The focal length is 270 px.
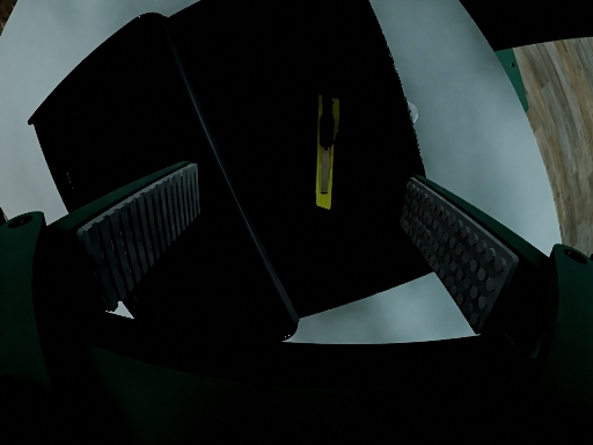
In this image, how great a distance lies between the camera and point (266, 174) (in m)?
0.220

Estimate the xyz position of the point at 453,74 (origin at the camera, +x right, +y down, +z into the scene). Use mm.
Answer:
(138, -130, 185)

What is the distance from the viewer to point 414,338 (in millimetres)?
304

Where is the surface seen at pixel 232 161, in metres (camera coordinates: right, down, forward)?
(-0.048, -0.046, 0.197)

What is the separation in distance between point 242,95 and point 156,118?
7.7 cm

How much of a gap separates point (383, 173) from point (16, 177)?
472 millimetres

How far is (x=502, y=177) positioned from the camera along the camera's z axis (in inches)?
8.60

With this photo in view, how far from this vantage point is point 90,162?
157mm

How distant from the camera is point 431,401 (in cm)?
1.7

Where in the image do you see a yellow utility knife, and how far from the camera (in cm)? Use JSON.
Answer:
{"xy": [327, 108], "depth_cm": 19.3}

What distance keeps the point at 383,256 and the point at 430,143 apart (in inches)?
4.37

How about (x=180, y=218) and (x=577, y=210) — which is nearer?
(x=180, y=218)

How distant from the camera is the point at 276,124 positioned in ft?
0.672

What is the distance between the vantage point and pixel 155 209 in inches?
2.88

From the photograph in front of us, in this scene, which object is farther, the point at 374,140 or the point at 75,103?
the point at 374,140

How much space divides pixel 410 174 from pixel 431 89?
0.273 feet

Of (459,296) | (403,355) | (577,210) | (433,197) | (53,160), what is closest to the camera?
(403,355)

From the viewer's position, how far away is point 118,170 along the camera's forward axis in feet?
0.524
